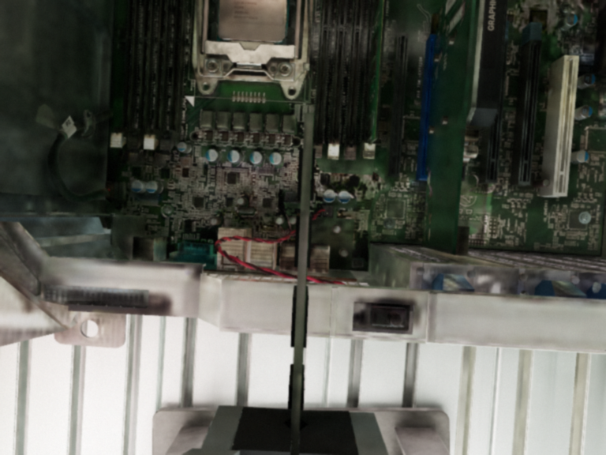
Centering the tool tip on the graphics card at column 477, row 65 calls for a sideways translation of 86mm to the right.
